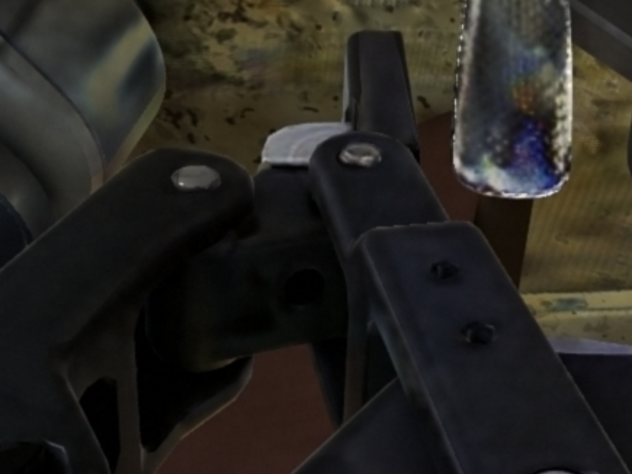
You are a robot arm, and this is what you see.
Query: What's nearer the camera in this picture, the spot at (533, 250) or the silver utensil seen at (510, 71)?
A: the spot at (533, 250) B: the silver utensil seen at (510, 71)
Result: B
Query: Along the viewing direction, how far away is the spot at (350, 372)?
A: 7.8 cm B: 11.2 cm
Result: B
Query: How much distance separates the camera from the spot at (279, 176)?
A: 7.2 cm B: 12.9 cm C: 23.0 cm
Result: B
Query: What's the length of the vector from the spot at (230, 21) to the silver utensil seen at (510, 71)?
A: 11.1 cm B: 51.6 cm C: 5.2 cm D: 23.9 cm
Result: D
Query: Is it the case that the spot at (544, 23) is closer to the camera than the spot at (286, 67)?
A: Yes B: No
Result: A
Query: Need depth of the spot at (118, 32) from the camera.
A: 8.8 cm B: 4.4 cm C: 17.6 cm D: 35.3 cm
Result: D
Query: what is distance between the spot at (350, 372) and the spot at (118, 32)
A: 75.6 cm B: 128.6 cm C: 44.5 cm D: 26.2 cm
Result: D
